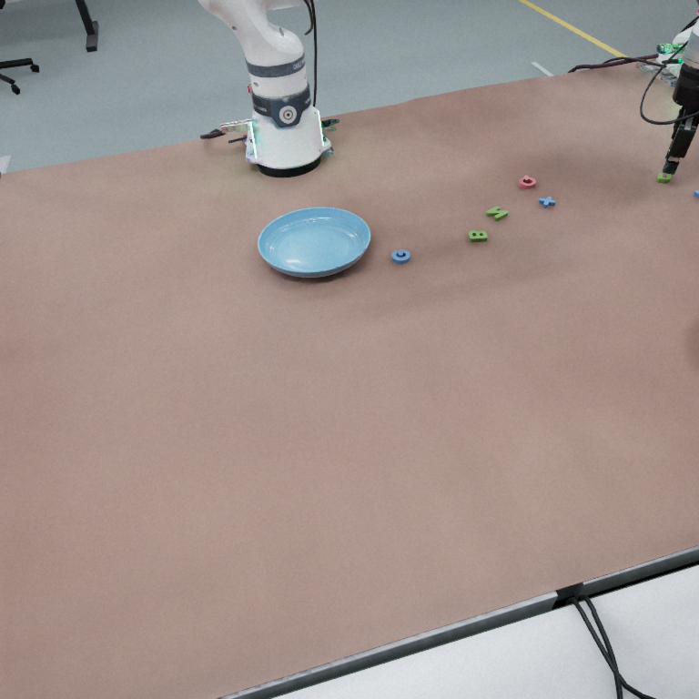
what's the real distance the blue plate seen at (346, 235) to pixel (6, 388)
Reply in plain English.
Roughly 23.6 inches in a straight line.
Say the depth of pixel (362, 179). Reply in plain English.
I'd say 47.1 inches.
Roughly how far is pixel (362, 179) from pixel (68, 380) in the actual scene? Reply in plain English.
They're about 27.1 inches apart.
Give me the range from the camera to the blue plate seen at (346, 235). Reply in plain English.
Maybe 41.5 inches.
Estimate the distance that separates pixel (460, 290) and pixel (146, 633). Reply in plain English.
~25.3 inches
In this picture, how far from the camera is pixel (146, 633)? Reply in plain English.
Pixel (146, 633) sits about 23.2 inches away.
the camera and pixel (360, 381) less than 16 inches apart? Reply YES or NO.
NO.
Estimate how far from the lens pixel (6, 388) is. Reply in plain English.
Depth: 33.3 inches.
